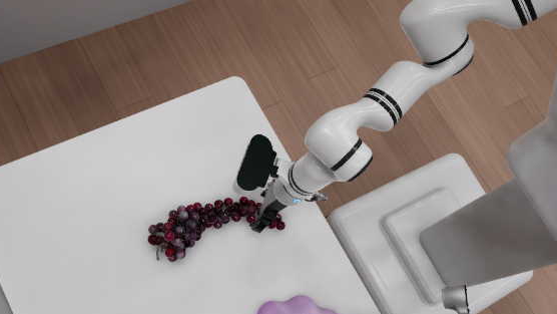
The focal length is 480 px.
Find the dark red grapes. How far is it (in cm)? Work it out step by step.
Location: (181, 240)
Opposite edges: (156, 245), (247, 197)
Span in pixels = √((247 - 156)² + (245 - 197)²) = 103 px
Actual span ≈ 19.7 cm
Distance = focal length × actual span / span in pixels = 480 × 19.7 / 103 = 91.8 cm
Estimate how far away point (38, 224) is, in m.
0.89
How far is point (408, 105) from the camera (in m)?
0.64
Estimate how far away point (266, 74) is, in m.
1.93
